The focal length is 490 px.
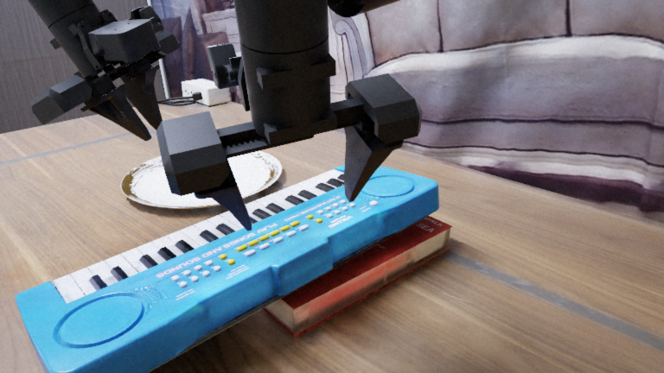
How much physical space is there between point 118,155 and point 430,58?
61.5cm

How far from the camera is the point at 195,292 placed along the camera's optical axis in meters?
0.41

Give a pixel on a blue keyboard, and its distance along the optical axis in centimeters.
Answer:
(117, 320), 37.9 centimeters

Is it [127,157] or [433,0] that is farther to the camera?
[127,157]

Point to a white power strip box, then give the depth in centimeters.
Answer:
(208, 96), 125.5 centimeters

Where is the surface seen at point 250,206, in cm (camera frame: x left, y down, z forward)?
(9.8, 2.4, 58.0)

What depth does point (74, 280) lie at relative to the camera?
18.11 inches

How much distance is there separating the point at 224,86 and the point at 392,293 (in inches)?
11.53

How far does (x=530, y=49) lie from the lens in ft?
2.42

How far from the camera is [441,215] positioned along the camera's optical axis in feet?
2.28

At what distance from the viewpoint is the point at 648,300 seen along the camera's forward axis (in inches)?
20.08

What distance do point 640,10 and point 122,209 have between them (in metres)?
0.77

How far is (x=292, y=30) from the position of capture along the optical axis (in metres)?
0.28

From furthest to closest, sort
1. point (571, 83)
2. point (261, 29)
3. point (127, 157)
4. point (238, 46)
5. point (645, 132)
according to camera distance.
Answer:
point (238, 46) > point (127, 157) > point (571, 83) > point (645, 132) > point (261, 29)

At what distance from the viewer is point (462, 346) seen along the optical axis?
454 millimetres

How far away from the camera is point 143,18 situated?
0.53 metres

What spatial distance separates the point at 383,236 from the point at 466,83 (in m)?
0.39

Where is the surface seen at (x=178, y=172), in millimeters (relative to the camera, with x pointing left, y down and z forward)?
(97, -9, 308)

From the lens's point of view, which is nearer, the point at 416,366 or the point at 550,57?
the point at 416,366
